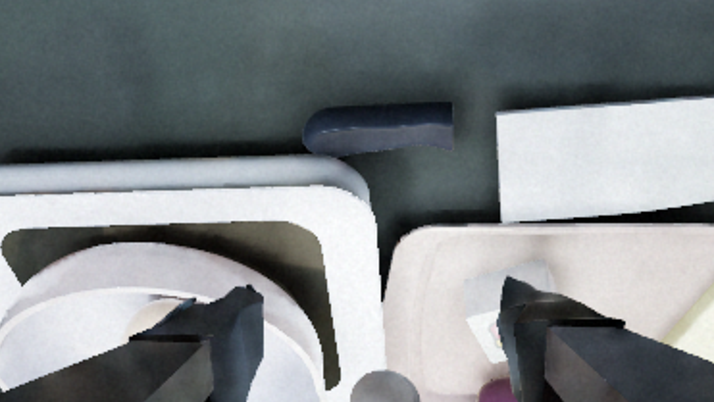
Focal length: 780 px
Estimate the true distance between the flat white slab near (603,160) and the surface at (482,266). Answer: 7.5cm
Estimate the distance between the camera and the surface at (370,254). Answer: 27.8cm
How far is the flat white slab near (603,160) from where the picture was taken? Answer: 28.2cm
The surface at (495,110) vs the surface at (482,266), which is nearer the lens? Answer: the surface at (495,110)
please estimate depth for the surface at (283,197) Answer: 25.8cm
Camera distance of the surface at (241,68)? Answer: 26.6cm
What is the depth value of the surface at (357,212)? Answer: 26.3cm
